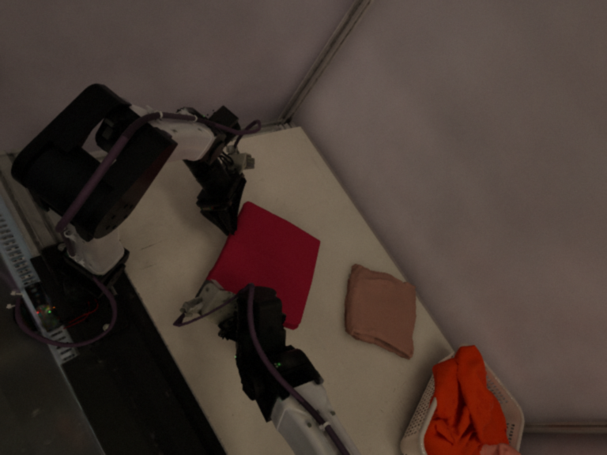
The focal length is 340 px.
Find the depth of point column 14, row 174.
0.316 m

Point column 300, row 105 vs the white plastic basket at column 416, row 443: is the first one nearer the camera?
no

How far away from the viewer does point column 438, row 106 sit?
0.869 m

Depth of point column 143, row 68 from the viewer?
0.693 m

ok so point column 35, row 426 and point column 224, row 18, which one is further away from the camera in this shot
point column 224, row 18

What's the depth to point column 518, row 411?
0.928 m

How far from the white plastic basket at column 416, row 443 is point column 35, row 426?
0.717 m

How far is point column 438, row 106 away from point column 224, row 18?
0.547 m

